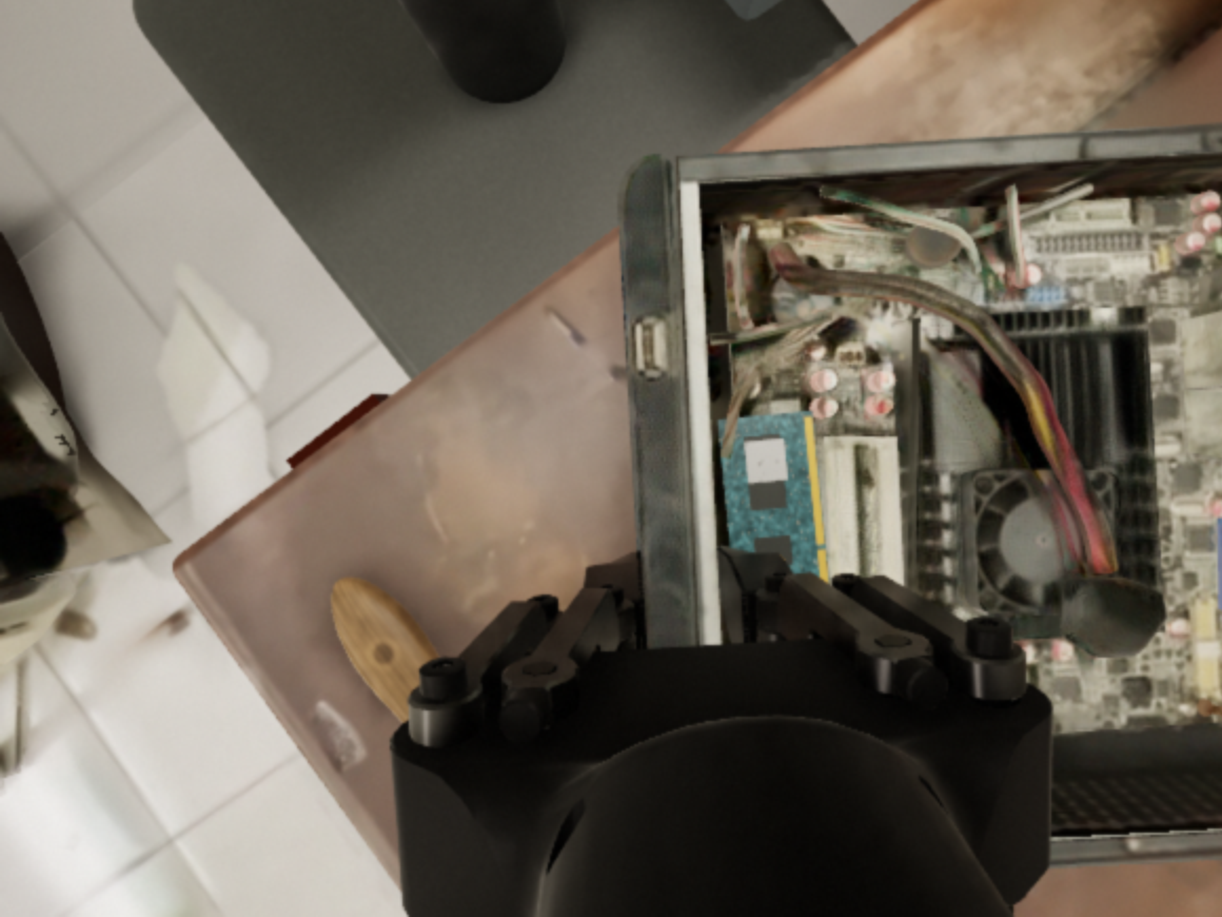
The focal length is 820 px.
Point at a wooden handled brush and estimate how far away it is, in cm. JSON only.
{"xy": [382, 622], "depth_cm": 26.8}
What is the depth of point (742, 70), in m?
0.82
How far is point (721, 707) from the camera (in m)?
0.12
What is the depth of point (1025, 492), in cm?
23.8
